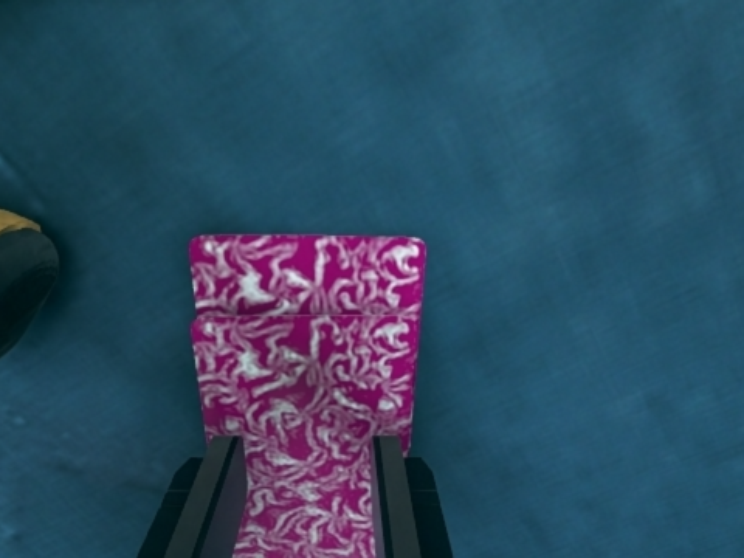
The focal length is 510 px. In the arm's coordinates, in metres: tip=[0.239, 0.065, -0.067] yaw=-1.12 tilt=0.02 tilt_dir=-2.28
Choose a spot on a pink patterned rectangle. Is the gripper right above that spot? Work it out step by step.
Pink patterned rectangle: pixel (270, 261)
Going straight down, the gripper lands at: (310, 431)
Offset right in the picture ≈ -0.009 m
Offset up in the picture ≈ 0.051 m
Picture right, in the arm's axes = (cos(yaw), sin(yaw)) = (cos(-1.12), sin(-1.12)) = (0.436, -0.900)
Picture up, in the arm's axes = (-sin(yaw), cos(yaw)) = (0.900, 0.436)
Move = offset right × picture right + offset up × picture up = -0.009 × (0.436, -0.900) + 0.051 × (0.900, 0.436) = (0.042, 0.030) m
Target = tip + move = (0.239, 0.065) + (0.042, 0.030) = (0.281, 0.095) m
Distance to move = √(0.042² + 0.030²) = 0.052 m
Lined up (within 0.02 m)? 0.052 ≥ 0.02, so no
